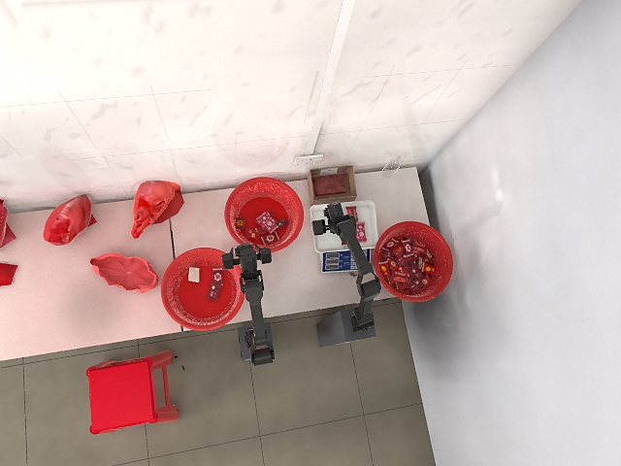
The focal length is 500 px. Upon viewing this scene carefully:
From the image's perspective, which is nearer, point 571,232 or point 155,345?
point 571,232

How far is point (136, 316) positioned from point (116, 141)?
0.780 meters

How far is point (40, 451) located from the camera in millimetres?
2622

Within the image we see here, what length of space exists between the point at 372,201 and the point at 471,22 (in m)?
1.009

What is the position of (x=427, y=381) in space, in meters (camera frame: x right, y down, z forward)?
(0.659, 0.834, 2.830)

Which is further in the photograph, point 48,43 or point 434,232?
point 434,232

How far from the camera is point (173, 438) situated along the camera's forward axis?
2.724 meters

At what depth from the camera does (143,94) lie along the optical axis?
148.1 cm

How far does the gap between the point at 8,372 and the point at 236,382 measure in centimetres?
121.5

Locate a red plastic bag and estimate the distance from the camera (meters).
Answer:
(76, 207), 2.067 meters

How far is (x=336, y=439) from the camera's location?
2.836m

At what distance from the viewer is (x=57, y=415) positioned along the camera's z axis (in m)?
2.677

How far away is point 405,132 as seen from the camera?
6.878 feet

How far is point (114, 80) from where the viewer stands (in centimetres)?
138.6

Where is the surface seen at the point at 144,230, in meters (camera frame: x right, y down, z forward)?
(-0.737, -0.011, 2.226)

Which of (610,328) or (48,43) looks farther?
(610,328)

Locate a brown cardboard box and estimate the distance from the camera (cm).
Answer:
(349, 183), 241.0 cm

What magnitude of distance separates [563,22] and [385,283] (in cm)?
117.9

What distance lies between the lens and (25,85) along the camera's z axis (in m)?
1.343

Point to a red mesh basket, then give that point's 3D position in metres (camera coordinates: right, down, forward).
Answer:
(187, 304), at (-0.529, 0.307, 2.165)
